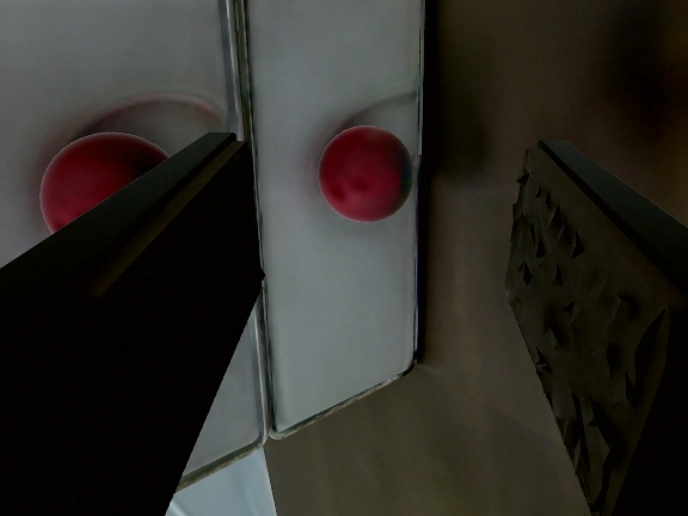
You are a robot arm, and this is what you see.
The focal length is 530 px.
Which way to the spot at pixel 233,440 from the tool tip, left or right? left
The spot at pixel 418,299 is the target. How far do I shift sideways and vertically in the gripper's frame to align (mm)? right by 13 millimetres, down by 85 millimetres
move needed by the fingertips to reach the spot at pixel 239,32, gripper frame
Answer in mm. left by 39 millimetres, up by 22 millimetres, forward by 77 millimetres
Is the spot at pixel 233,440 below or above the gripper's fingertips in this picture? below
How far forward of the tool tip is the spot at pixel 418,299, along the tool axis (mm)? 117 millimetres
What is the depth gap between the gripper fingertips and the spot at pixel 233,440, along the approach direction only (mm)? 49 millimetres
